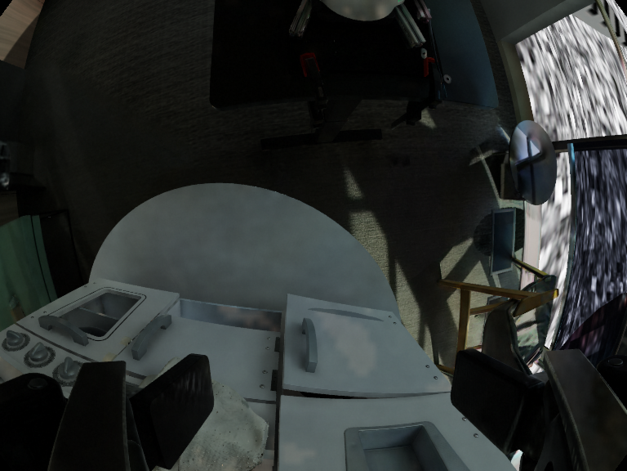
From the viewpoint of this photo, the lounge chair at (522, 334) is 1.12 m away.
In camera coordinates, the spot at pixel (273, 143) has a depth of 1.17 m.
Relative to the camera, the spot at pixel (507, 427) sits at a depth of 0.04 m.
